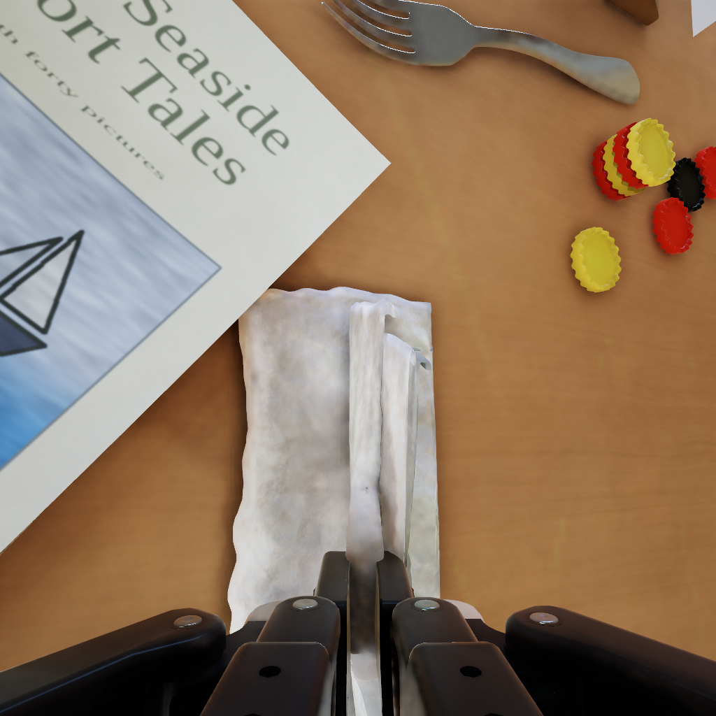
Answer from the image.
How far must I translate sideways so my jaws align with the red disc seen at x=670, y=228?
17.8 cm right

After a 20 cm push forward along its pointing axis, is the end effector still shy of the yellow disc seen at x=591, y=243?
no

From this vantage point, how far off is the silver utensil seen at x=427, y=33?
roughly 20.9 cm

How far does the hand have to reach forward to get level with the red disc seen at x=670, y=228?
roughly 14.5 cm

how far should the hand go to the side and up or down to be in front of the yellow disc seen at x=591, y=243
11.5 cm right, then 13.0 cm up

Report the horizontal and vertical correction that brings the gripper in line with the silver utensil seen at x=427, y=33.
2.7 cm right, then 20.3 cm up

